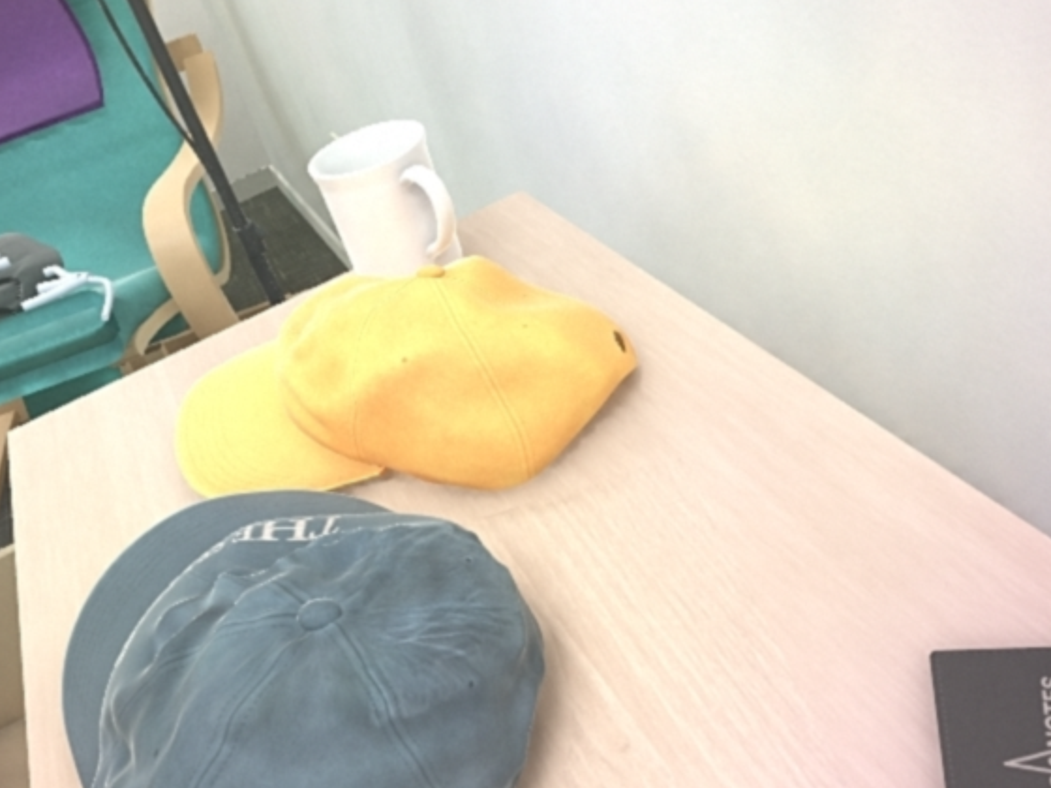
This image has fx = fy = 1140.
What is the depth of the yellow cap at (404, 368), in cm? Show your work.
Physical size ≈ 9.9 cm
Edges: (402, 278), (408, 474)
Size in the image = √((408 - 402)² + (474 - 278)²) = 196 px
Depth = focal length × physical size / size in the image = 1140 × 9.9 / 196 = 57.6 cm
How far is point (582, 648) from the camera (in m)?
0.457
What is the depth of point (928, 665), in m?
0.402
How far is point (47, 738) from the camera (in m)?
0.510
